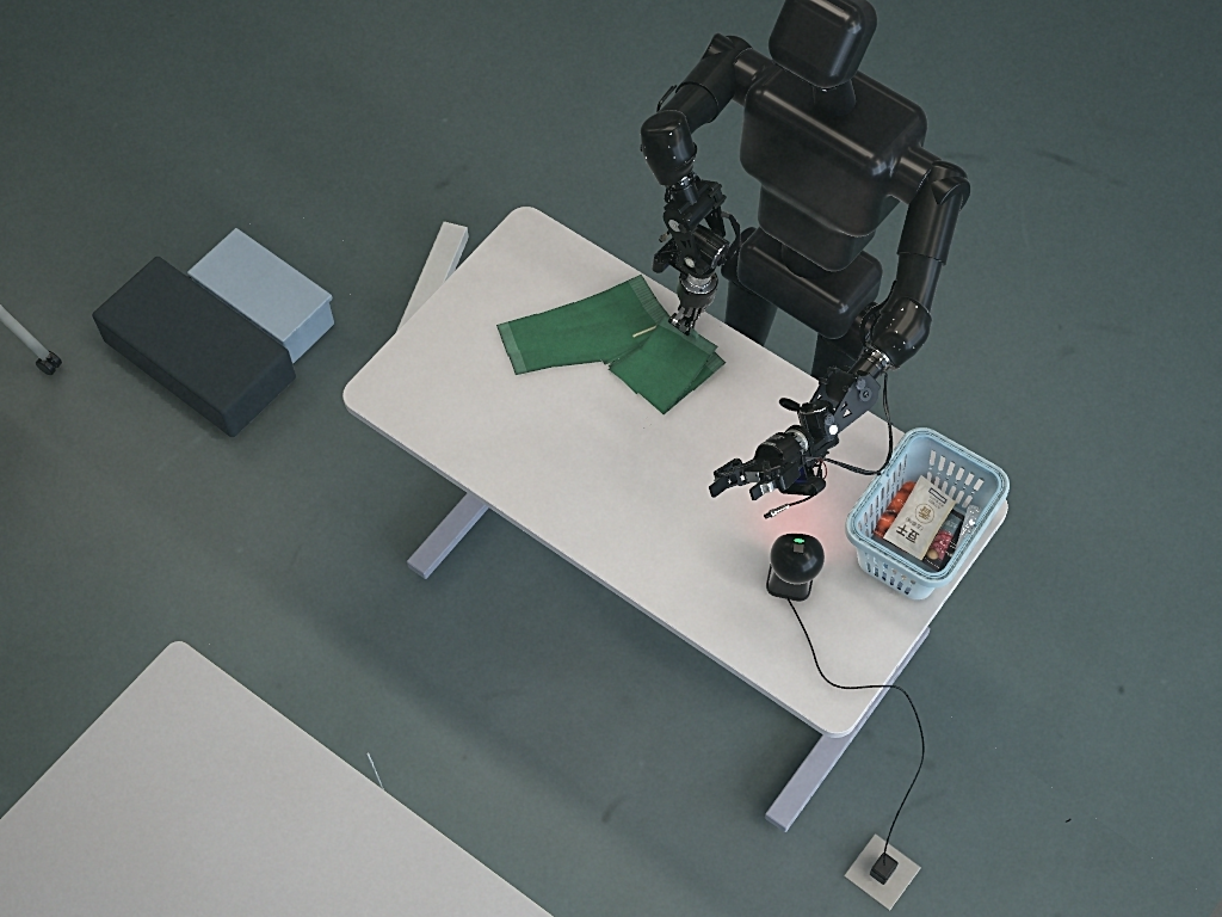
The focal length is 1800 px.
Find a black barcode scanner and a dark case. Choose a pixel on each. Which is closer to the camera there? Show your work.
Black barcode scanner: at (795, 553), depth ≈ 322.6 cm
Dark case: at (148, 333), depth ≈ 437.4 cm
Depths: 322.6 < 437.4
Closer to the camera: black barcode scanner
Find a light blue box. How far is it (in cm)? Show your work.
Position in the image: (263, 275)
Opposite edges: (213, 247), (321, 336)
Apparent size = √((321 − 213)² + (336 − 247)²) = 140 px
Physical size ≈ 35.0 cm
Depth = focal length × physical size / apparent size = 1800 × 35.0 / 140 = 450.0 cm
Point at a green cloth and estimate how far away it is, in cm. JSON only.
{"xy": [605, 337], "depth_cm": 361.5}
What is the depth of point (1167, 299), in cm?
455.0
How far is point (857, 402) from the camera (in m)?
3.146
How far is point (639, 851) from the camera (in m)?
3.875
